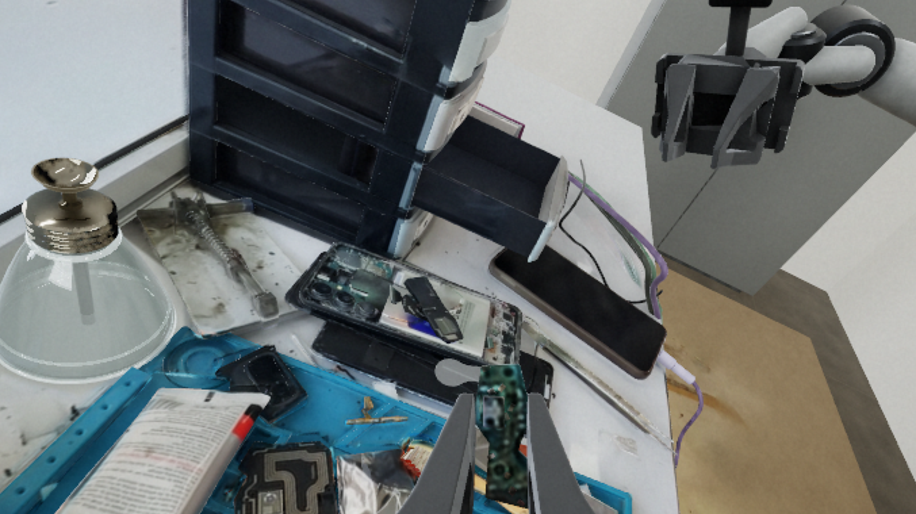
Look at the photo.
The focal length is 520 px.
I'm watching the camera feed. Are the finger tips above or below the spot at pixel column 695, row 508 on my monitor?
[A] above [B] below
A
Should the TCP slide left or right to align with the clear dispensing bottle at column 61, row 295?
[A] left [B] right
A
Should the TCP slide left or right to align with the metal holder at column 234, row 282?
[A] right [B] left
B
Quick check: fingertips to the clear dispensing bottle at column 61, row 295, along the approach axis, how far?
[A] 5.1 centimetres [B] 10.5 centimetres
B
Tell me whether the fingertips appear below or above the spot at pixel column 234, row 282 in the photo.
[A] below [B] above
A
